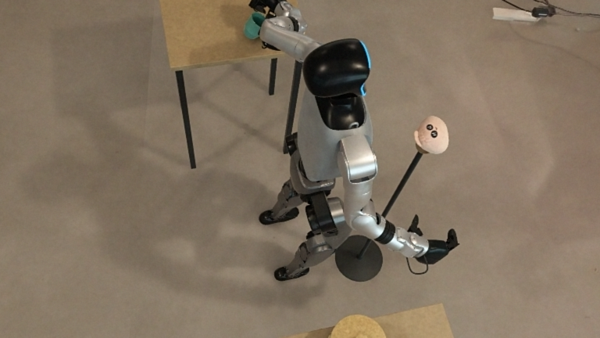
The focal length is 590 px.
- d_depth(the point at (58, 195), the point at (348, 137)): 1.02 metres.
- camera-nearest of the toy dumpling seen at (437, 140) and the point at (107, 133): The toy dumpling seen at (437, 140).
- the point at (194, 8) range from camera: 1.88 metres.
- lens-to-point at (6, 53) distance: 2.59 metres.
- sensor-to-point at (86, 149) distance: 2.42 metres.
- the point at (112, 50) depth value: 2.65 metres.
